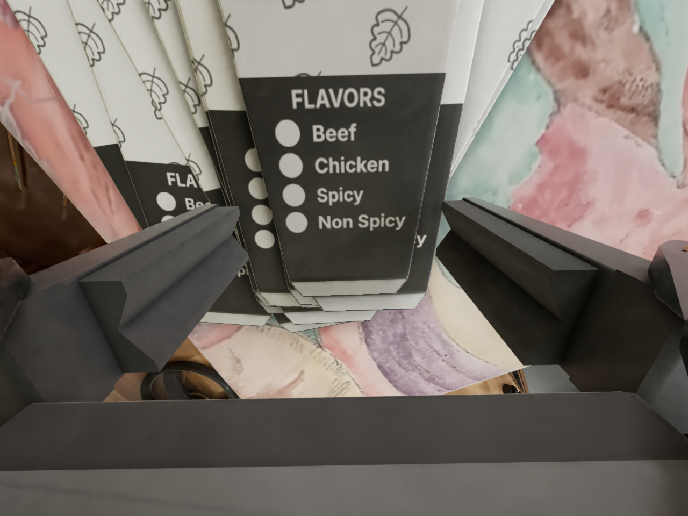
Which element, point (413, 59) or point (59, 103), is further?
point (59, 103)

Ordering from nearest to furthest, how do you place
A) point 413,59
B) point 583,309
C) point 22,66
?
point 583,309, point 413,59, point 22,66

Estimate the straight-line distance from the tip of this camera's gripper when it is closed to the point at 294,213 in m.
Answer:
0.020

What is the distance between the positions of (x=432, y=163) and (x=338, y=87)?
45 millimetres

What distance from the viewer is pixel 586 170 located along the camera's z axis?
133 mm

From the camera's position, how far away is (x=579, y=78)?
0.117 m

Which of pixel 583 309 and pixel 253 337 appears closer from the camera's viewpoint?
pixel 583 309

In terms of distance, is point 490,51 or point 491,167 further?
point 491,167

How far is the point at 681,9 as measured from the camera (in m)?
0.108

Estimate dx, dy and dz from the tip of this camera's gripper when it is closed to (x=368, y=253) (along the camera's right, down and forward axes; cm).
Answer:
(1.2, 1.2, 0.9)

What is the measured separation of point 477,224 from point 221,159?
3.92 inches

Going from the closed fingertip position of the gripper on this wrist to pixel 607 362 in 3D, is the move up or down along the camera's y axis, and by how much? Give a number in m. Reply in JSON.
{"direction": "down", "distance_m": 0.031}

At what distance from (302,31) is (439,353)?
18.4 centimetres

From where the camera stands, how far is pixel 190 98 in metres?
0.104

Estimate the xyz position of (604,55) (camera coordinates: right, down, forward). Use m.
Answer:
(0.111, -0.086, 0.113)

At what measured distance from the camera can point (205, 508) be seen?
16 mm

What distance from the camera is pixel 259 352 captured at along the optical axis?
0.175 meters

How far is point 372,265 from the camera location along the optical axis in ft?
0.397

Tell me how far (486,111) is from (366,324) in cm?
12.8

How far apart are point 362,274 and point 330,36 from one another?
0.089 m

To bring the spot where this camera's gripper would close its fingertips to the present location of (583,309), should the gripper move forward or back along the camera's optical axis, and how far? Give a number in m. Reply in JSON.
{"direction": "back", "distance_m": 0.062}

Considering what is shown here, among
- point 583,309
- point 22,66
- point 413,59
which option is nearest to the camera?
point 583,309

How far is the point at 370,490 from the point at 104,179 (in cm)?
17.2

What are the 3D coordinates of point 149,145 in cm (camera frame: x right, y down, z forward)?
(-8.6, -5.0, 11.8)

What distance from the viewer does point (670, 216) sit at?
0.144 meters

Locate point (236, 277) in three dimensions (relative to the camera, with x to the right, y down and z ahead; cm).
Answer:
(-5.8, 1.1, 14.4)

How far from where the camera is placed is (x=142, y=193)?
0.416ft
